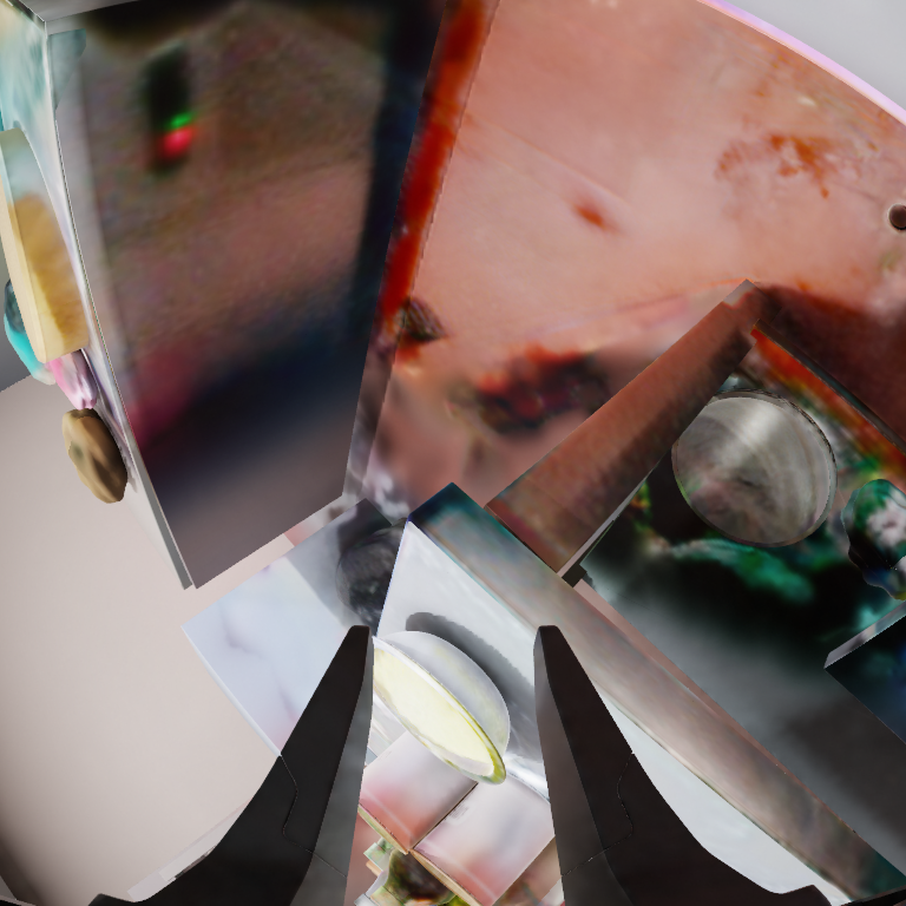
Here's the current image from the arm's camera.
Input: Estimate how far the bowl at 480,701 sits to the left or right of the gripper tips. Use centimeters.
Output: Right: 2.6 centimeters
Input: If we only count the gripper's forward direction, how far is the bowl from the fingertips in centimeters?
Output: Approximately 11.1 centimeters
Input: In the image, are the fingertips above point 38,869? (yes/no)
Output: Yes
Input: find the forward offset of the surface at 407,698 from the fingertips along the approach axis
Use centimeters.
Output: Approximately 14.5 centimeters
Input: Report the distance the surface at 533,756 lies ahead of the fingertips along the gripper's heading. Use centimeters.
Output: Approximately 10.0 centimeters
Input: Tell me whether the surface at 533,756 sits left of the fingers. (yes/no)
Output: No
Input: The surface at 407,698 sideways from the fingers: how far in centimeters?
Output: Left: 3.2 centimeters
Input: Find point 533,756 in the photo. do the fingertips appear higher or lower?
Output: Higher
